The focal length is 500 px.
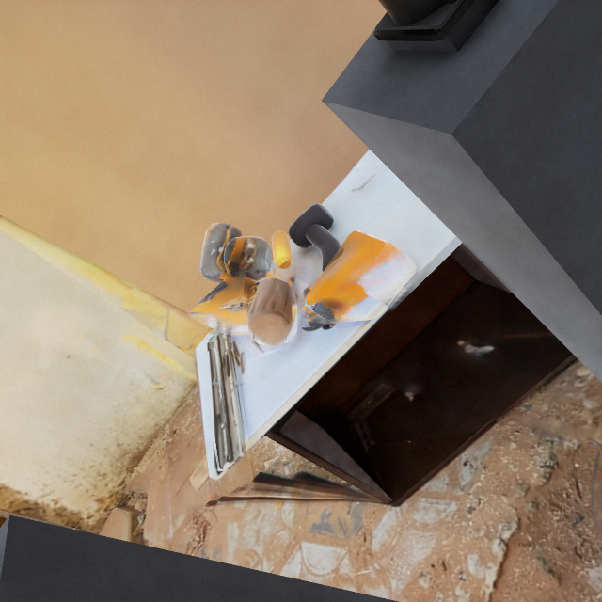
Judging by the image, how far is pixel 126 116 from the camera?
47.53 inches

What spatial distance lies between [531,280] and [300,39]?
1141 mm

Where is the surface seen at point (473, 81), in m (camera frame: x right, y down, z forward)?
(0.076, -0.097, 0.222)

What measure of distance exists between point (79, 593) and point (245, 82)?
118.5 centimetres

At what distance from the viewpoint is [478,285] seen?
121.6 centimetres

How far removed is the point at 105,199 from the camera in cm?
123.7

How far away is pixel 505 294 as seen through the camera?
1153 mm

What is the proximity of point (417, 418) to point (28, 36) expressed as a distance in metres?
1.23

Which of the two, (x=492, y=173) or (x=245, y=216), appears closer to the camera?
(x=492, y=173)

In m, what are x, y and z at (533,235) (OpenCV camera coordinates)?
(0.122, -0.034, 0.263)

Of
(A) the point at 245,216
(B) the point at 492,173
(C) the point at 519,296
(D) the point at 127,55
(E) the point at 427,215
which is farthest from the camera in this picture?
(A) the point at 245,216

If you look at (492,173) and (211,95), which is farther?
(211,95)

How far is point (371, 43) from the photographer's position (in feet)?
1.04

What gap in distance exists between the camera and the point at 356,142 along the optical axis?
139.8 centimetres

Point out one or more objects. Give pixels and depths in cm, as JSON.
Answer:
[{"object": "drawer slide", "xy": [225, 346], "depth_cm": 96.6}, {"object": "orange white block", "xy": [351, 272], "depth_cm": 68.8}, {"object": "metal strips", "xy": [224, 454], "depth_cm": 80.5}, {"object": "brown cylinder", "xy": [279, 307], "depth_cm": 78.0}, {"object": "pale yellow sheet", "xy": [170, 326], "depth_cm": 137.9}]

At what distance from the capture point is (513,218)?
262 mm

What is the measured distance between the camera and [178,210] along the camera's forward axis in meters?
1.29

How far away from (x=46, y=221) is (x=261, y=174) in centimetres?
54.4
